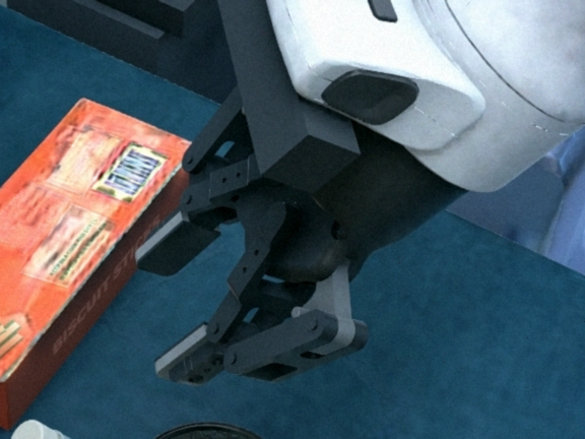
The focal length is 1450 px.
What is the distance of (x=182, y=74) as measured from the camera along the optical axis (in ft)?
3.81

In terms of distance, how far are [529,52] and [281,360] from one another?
0.16m

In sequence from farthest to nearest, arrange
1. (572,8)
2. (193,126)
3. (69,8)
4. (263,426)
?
(69,8), (193,126), (263,426), (572,8)

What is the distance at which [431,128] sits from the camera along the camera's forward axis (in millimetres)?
506

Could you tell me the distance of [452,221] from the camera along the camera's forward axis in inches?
38.96

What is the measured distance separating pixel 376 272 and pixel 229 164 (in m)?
0.32

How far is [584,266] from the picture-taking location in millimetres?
1533

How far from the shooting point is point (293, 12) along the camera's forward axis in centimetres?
48.7

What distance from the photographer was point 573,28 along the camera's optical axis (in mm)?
482

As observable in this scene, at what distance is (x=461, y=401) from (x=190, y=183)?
1.033 feet

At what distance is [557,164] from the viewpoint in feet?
3.65

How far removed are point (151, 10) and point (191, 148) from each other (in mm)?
463

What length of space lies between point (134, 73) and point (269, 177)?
57.6cm

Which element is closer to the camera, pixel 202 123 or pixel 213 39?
pixel 202 123

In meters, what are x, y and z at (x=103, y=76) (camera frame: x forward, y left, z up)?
(1.050, 0.138, 0.104)

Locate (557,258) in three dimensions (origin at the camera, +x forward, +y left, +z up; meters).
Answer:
(1.268, -0.232, -0.034)

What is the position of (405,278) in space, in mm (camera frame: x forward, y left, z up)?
(951, -75, -39)

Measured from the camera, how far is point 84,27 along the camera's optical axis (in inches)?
44.06

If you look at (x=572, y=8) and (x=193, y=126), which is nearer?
(x=572, y=8)

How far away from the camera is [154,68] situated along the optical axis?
1.11 m

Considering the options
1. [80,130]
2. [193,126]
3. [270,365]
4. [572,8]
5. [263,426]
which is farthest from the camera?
[193,126]

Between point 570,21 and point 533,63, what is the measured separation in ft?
0.06
